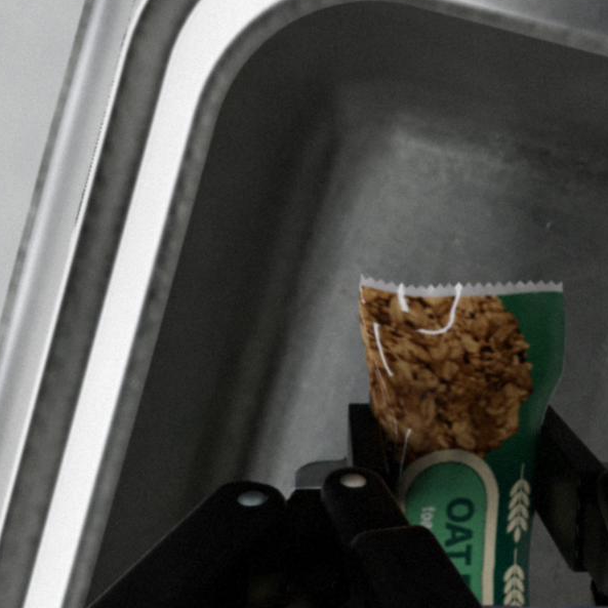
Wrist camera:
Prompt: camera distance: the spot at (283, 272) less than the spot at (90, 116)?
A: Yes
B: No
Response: B

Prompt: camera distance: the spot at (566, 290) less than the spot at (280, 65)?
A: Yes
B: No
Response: B

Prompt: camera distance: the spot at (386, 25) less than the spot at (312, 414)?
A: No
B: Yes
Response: B

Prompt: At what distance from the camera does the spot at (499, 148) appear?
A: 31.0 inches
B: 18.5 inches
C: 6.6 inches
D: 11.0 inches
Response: D

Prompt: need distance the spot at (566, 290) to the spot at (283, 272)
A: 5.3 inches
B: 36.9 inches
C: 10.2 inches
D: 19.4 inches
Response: A

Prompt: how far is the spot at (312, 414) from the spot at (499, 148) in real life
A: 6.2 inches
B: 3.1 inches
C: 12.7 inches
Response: A

